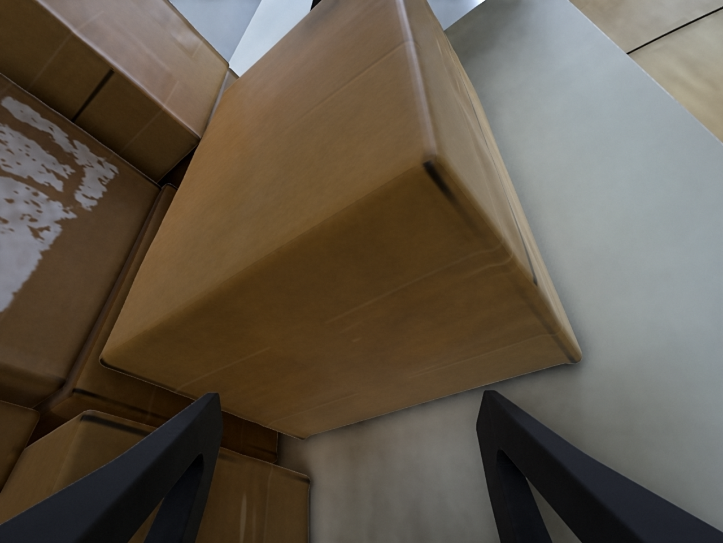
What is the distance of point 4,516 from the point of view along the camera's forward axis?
0.370ft

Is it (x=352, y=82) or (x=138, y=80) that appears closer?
(x=352, y=82)

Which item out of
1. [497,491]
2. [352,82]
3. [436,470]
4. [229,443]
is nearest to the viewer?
[497,491]

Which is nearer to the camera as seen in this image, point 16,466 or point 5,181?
point 16,466

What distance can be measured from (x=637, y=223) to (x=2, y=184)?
0.246 metres

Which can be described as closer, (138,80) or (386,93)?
(386,93)

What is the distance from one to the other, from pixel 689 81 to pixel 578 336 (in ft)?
4.168

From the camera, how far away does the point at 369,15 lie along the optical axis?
0.476ft

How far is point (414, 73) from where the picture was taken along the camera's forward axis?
0.099m

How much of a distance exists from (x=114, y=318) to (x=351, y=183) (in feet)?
0.429

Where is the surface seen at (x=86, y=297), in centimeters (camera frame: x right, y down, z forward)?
(-11.4, 1.1, 16.6)

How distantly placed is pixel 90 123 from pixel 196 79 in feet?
0.252

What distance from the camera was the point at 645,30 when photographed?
3.965 ft

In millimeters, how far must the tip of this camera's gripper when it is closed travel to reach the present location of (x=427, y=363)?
37

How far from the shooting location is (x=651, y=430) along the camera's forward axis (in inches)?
4.54

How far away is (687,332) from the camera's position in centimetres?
12.2

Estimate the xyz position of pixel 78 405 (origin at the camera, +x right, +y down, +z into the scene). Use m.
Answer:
(-0.100, 0.047, 0.142)

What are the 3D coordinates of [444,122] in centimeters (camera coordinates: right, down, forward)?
(2.0, -3.5, 9.4)

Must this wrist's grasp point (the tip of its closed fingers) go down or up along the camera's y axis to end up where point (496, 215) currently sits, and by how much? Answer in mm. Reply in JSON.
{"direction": "up", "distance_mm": 51}

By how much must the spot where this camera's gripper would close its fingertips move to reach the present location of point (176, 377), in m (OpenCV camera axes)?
(-0.064, 0.001, 0.035)

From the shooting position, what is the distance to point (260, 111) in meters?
0.168

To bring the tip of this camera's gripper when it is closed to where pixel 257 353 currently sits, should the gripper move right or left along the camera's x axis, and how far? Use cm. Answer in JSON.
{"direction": "left", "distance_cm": 3.1}

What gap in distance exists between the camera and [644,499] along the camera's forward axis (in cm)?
6.2

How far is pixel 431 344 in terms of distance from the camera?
0.126 meters

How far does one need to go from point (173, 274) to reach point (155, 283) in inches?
0.51

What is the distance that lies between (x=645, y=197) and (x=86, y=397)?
0.717ft

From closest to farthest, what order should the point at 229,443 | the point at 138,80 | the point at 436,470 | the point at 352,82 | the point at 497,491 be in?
the point at 497,491, the point at 352,82, the point at 436,470, the point at 229,443, the point at 138,80
